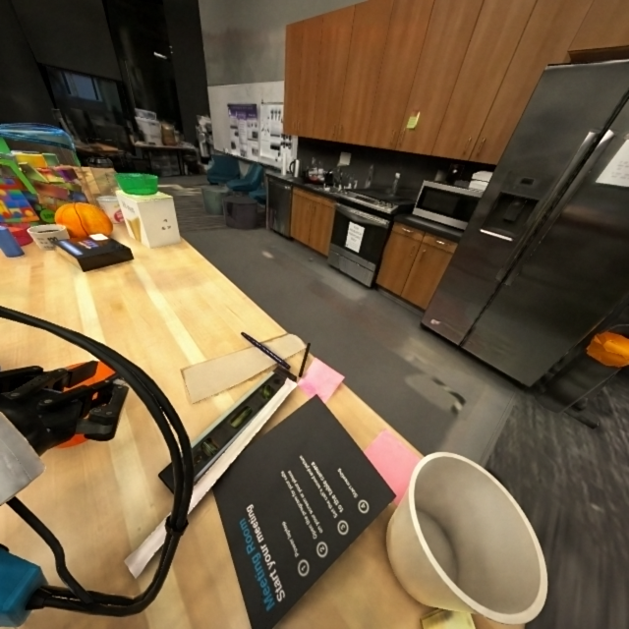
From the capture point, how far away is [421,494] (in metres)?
0.269

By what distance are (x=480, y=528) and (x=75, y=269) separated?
0.988m

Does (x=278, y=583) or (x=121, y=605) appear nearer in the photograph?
(x=121, y=605)

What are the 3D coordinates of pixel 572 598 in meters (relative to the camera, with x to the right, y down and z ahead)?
(1.043, 1.147, 0.949)

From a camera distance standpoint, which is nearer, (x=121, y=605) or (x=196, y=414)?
(x=121, y=605)

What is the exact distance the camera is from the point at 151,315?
53.1cm

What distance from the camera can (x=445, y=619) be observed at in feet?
0.724

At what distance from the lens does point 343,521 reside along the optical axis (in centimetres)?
24.5

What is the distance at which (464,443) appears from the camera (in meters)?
1.418

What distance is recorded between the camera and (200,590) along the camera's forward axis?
8.79 inches

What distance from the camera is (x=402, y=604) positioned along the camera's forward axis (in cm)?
22.9

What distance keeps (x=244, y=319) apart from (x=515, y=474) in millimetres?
1736

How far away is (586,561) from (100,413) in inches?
75.70

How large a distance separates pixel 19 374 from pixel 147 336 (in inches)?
9.72

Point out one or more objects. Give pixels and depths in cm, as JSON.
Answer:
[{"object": "black spirit level", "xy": [244, 412], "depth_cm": 35.6}, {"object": "long white strip", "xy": [265, 413], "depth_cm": 35.0}, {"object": "black box", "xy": [107, 253], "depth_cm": 66.9}, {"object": "dark folded card", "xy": [333, 488], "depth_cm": 26.5}, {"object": "white box", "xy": [153, 226], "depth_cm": 78.6}, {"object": "cup", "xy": [502, 567], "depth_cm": 20.2}]

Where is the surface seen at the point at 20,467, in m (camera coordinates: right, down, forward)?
(-0.158, 0.082, 0.126)

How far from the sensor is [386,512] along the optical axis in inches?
11.29

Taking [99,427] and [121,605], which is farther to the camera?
[99,427]
